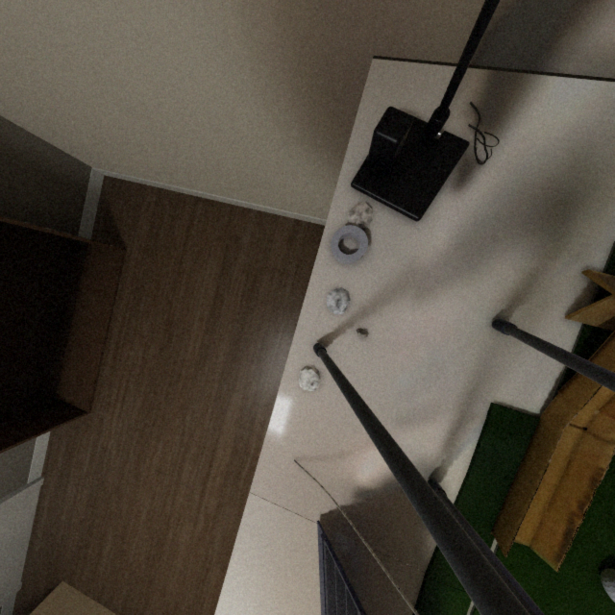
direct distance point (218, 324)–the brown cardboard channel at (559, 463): 129.3 centimeters
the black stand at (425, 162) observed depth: 28.7 centimeters
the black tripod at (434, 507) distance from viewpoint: 8.3 centimeters
